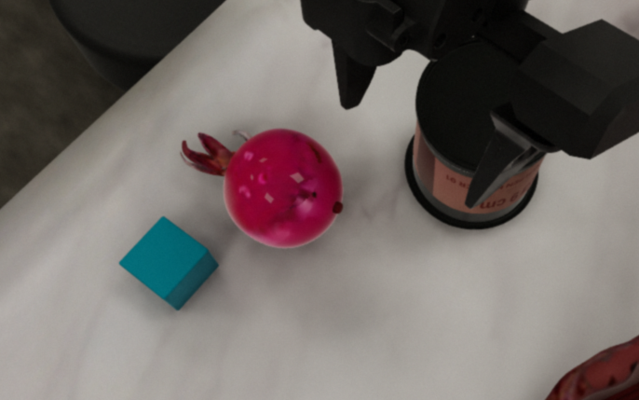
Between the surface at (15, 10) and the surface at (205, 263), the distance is 1188mm.
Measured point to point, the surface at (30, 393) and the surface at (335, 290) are 215mm apart.
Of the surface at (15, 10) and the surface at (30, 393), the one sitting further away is the surface at (15, 10).
